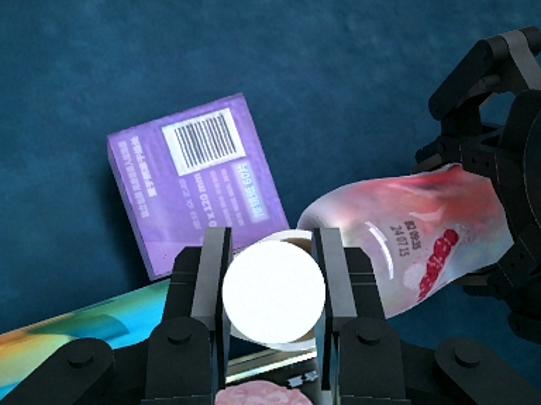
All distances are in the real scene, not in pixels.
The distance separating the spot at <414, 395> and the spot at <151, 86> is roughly 261 mm.
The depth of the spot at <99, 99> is 342 mm.
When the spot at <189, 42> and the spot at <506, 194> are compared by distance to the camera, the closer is the spot at <506, 194>.
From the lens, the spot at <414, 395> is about 126 mm away.
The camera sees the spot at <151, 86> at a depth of 349 mm.
